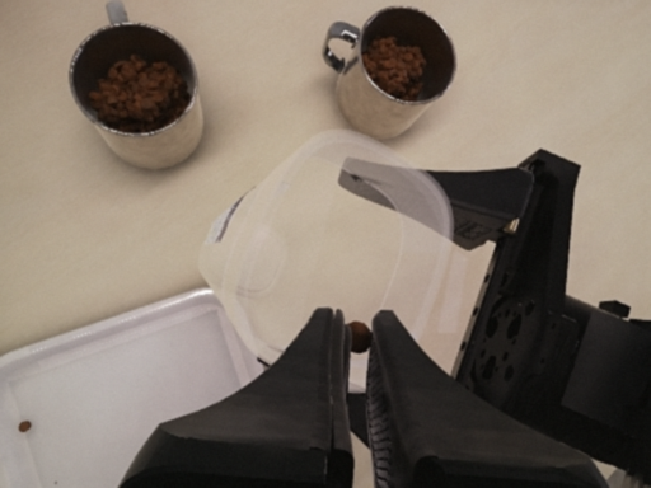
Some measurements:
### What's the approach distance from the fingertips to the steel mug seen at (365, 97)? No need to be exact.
27 centimetres

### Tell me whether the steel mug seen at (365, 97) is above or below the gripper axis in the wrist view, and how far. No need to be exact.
Up 5 centimetres

